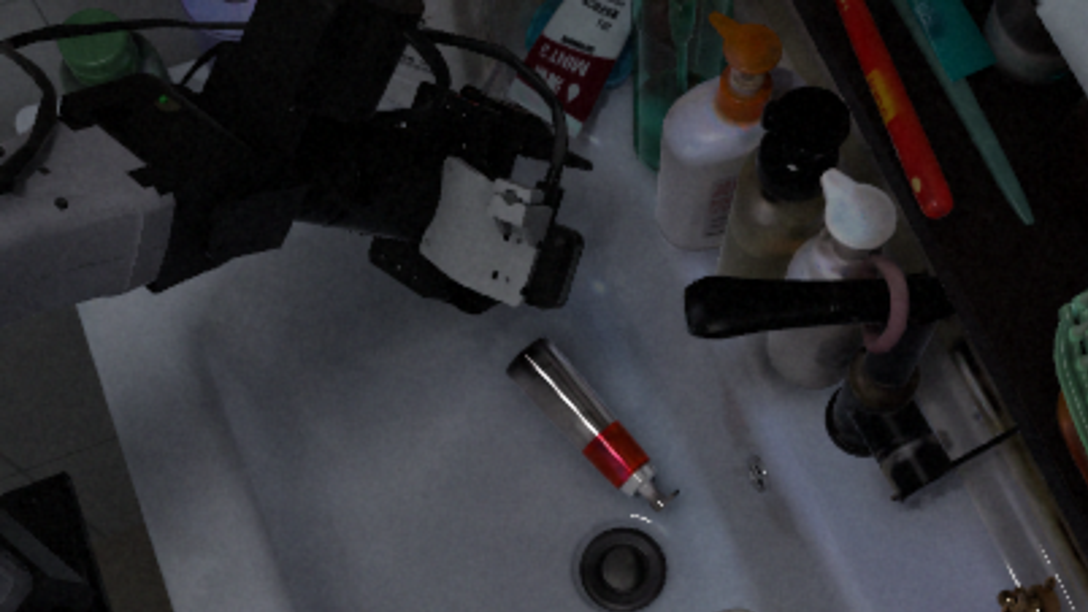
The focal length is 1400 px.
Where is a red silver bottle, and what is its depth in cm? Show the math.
Location: (634, 469)
Edges: (522, 351), (668, 506)
Size in the image = √((668 − 522)² + (506 − 351)²) = 213 px
Physical size ≈ 15.2 cm
Depth = focal length × physical size / size in the image = 1400 × 15.2 / 213 = 99.9 cm
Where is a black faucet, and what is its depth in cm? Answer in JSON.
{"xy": [870, 431], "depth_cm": 84.3}
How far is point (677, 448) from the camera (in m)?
1.035
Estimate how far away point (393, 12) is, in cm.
61.7
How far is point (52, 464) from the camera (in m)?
1.431
